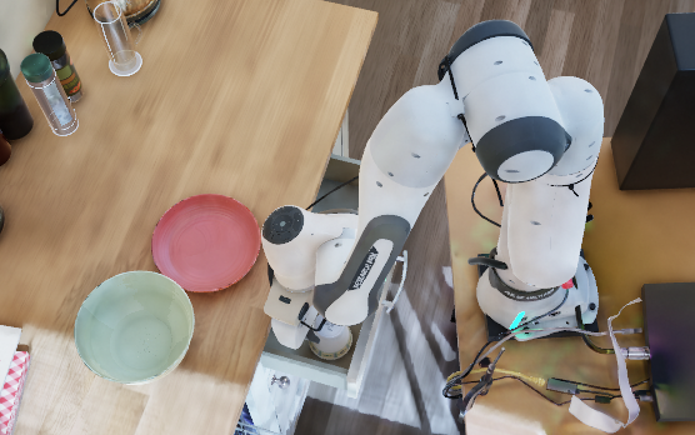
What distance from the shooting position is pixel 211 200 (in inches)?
64.84

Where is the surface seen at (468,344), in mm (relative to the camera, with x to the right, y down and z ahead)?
(225, 237, 1680)

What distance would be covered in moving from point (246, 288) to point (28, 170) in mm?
494

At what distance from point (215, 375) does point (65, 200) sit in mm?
455

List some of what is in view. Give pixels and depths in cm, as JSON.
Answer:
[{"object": "pale green bowl", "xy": [151, 335], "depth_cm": 152.9}, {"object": "red plate", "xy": [208, 248], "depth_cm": 161.4}]

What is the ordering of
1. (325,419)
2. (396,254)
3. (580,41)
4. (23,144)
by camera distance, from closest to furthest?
(396,254)
(23,144)
(325,419)
(580,41)

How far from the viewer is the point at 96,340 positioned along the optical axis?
149.9 cm

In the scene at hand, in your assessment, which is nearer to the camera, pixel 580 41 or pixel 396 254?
pixel 396 254

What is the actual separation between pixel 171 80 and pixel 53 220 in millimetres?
370

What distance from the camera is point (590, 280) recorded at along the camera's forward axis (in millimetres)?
1704

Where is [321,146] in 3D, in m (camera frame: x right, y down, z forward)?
(-0.049, -0.135, 1.719)

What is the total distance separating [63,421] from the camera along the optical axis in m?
1.469

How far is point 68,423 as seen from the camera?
146.8 cm

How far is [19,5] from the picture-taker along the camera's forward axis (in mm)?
1748

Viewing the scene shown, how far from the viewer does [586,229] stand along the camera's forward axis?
1784 mm

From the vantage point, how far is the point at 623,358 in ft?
5.344

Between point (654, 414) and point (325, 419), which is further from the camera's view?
point (325, 419)

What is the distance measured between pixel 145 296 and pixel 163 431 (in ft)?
0.761
